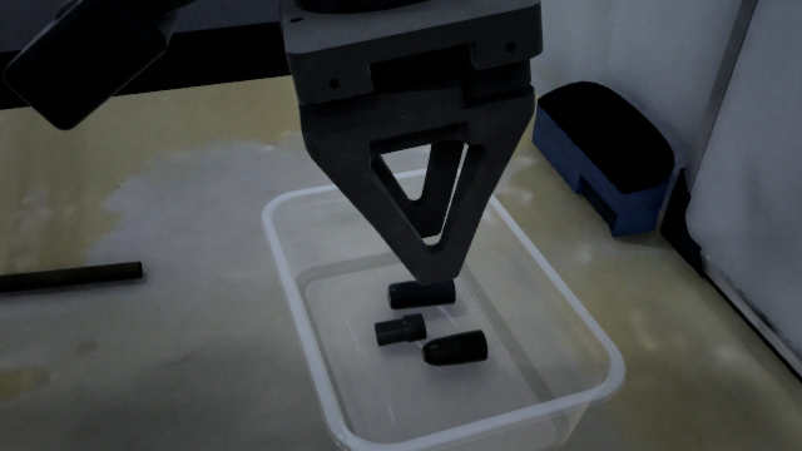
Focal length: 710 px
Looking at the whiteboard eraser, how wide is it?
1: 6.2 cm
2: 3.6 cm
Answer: 1
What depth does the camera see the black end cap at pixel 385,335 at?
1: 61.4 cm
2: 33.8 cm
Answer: 2
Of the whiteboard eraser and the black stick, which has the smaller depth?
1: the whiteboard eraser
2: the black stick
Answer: 2
